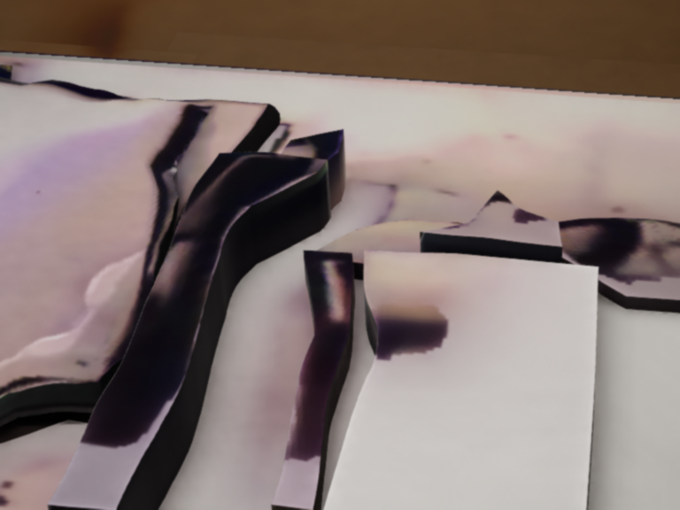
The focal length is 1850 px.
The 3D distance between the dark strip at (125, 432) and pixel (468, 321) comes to 37 centimeters.
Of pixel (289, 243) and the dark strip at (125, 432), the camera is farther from pixel (289, 243).
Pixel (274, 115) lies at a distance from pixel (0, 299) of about 49 centimeters.
